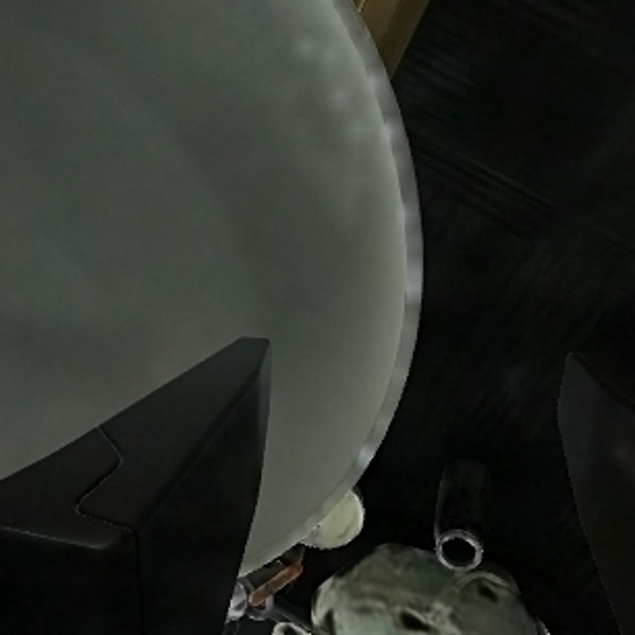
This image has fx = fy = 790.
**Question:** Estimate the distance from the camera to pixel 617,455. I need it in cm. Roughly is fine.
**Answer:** 9

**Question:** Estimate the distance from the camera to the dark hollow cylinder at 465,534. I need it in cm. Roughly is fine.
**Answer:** 104

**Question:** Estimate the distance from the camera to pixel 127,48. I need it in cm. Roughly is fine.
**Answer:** 19

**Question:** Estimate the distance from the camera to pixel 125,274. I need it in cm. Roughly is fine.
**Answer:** 22

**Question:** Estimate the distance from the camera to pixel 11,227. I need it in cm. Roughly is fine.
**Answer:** 22

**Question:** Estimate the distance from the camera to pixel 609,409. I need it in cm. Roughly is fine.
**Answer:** 9

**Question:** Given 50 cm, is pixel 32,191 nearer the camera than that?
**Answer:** Yes.

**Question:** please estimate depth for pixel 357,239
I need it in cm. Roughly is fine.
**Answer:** 18

